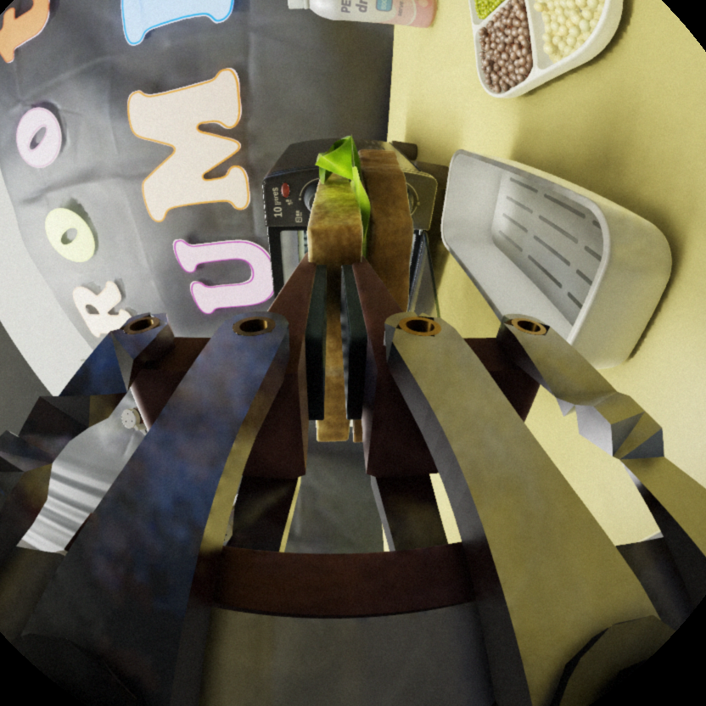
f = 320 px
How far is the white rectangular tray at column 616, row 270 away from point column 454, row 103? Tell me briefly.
~0.307 metres

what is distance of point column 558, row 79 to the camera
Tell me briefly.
Somewhere near 0.108 metres.

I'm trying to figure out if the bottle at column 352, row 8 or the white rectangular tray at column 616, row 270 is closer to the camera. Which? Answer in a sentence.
It's the white rectangular tray.

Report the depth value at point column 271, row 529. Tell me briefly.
Somewhere near 0.043 metres.

